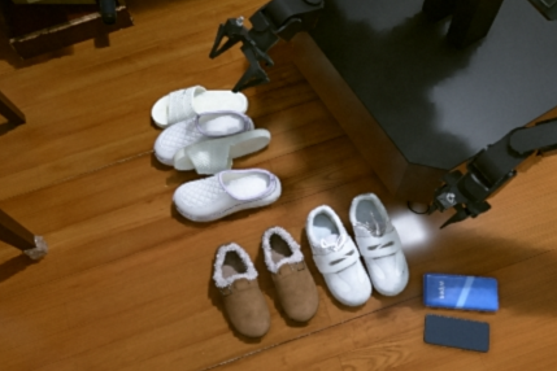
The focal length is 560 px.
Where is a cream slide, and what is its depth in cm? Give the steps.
Pixel: (209, 156)
Edge pixels: (174, 166), (267, 144)
Span in pixels = sqrt((267 - 174)**2 + (166 - 144)**2) = 96 px
True span ~ 25.5 cm
Depth = focal length * true span / span in pixels = 560 * 25.5 / 96 = 148.8 cm
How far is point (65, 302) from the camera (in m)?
1.393
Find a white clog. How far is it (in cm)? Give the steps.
Pixel: (234, 184)
Edge pixels: (176, 207), (277, 178)
Span in pixels = sqrt((277 - 176)**2 + (207 - 178)**2) = 105 px
True span ~ 26.5 cm
Depth = focal length * true span / span in pixels = 560 * 26.5 / 105 = 141.3 cm
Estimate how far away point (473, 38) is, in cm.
127.4
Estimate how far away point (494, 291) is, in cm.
131.4
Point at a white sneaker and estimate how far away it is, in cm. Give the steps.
Pixel: (335, 260)
Edge pixels: (313, 210), (360, 304)
Span in pixels = sqrt((360 - 313)**2 + (304 - 210)**2) = 105 px
True span ~ 24.9 cm
Depth = focal length * true span / span in pixels = 560 * 24.9 / 105 = 132.8 cm
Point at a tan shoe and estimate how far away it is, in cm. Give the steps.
Pixel: (243, 289)
Edge pixels: (222, 243), (259, 338)
Span in pixels = sqrt((259 - 222)**2 + (338 - 243)**2) = 102 px
True span ~ 23.6 cm
Depth = focal length * true span / span in pixels = 560 * 23.6 / 102 = 129.6 cm
